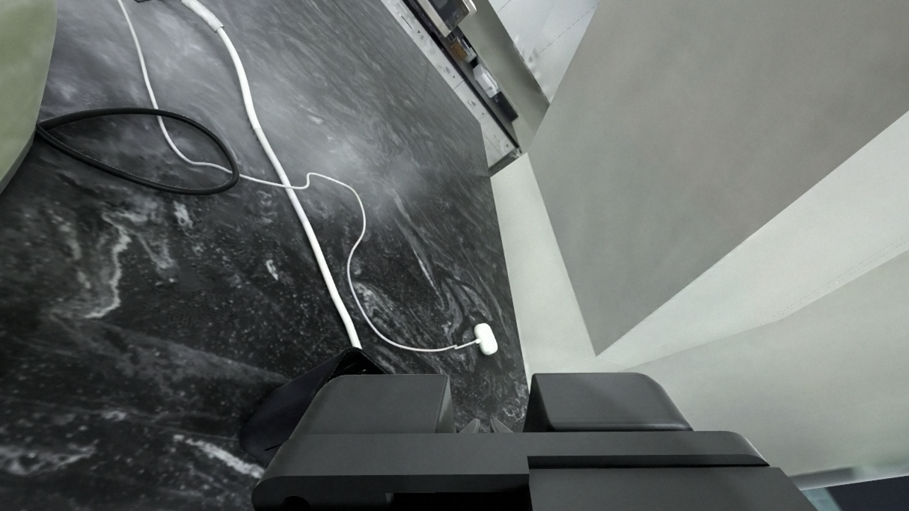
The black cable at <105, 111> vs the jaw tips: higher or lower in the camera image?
Higher.
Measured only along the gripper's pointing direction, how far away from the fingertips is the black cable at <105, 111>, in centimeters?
19.4 cm.
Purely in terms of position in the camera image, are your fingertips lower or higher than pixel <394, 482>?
Higher.
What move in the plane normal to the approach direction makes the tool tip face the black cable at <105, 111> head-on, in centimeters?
33.3 cm left, 14.6 cm up.
